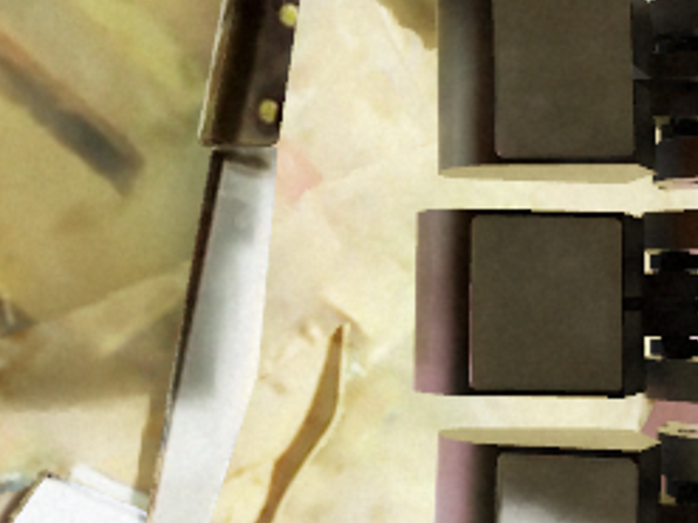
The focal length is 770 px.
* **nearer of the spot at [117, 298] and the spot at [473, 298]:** The spot at [473, 298].
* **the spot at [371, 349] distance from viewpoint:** 21.7 centimetres.
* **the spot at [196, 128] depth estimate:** 19.2 centimetres.
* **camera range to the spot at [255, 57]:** 18.6 centimetres.
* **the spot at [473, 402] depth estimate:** 23.4 centimetres.
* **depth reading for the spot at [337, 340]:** 21.2 centimetres.
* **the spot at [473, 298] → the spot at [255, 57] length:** 9.8 centimetres.
